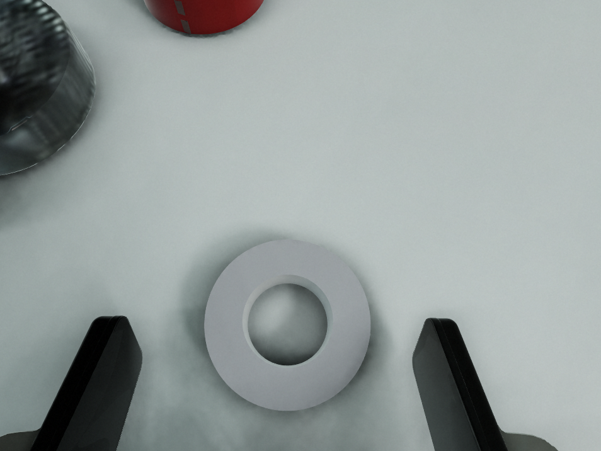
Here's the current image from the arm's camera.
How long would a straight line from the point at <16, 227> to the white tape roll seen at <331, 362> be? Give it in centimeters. 11 cm
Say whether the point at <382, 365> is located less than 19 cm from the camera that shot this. Yes
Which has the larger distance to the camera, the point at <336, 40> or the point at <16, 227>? The point at <336, 40>
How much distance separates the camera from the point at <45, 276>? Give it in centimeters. 13 cm
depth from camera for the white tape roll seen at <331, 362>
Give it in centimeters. 10 cm
